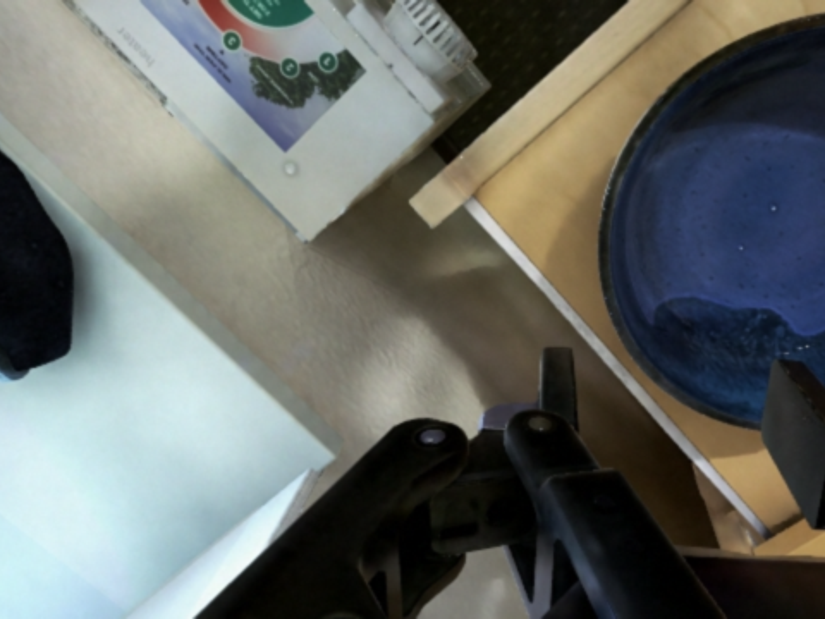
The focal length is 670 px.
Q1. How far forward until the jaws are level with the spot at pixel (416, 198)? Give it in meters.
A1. 0.178 meters.

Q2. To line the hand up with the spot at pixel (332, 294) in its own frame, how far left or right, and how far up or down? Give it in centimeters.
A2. Left by 17.4 centimeters / down by 6.7 centimeters.

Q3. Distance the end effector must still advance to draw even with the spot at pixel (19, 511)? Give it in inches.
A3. 4.7 inches.

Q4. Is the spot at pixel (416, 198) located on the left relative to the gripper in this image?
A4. Yep.

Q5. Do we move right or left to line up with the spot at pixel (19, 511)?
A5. Left.

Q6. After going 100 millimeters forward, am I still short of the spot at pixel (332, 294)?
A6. Yep.

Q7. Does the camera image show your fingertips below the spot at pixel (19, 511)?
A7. Nope.

